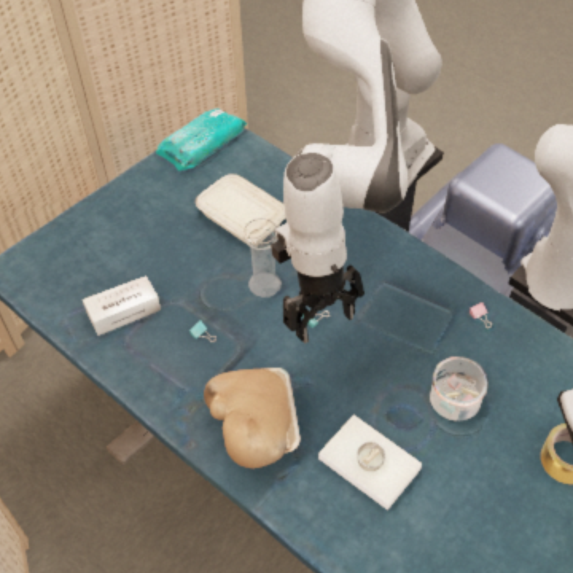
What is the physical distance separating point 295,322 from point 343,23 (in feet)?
1.547

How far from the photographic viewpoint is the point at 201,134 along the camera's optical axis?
6.454 ft

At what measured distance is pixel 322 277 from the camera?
133.6 centimetres

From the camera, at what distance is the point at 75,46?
7.312ft

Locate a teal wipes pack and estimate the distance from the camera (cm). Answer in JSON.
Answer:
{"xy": [185, 139], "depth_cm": 196.3}

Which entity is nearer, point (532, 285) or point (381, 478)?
point (381, 478)

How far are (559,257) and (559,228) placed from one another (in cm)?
6.5

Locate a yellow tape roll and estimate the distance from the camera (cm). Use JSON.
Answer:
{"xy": [557, 433], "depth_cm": 149.1}

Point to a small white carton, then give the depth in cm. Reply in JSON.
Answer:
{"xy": [115, 307], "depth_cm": 167.4}

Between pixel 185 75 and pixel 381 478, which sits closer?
pixel 381 478

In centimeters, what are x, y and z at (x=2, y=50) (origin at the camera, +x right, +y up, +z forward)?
(-64.9, 54.2, 202.8)

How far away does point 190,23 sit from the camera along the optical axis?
2.388 m

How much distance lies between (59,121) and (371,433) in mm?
1293

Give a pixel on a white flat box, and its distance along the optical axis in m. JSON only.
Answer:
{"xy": [387, 476], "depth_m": 1.465}

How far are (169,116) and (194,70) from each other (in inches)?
6.31

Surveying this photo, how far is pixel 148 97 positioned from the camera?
8.146 feet

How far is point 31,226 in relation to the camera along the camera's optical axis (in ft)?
7.831

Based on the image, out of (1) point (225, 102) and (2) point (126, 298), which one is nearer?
(2) point (126, 298)

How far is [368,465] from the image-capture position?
1479 millimetres

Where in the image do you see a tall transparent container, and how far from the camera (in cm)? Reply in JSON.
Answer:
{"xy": [258, 229], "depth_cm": 166.6}

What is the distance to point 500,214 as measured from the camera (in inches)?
73.05

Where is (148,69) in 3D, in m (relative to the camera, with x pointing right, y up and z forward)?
(-0.378, 0.601, 2.414)
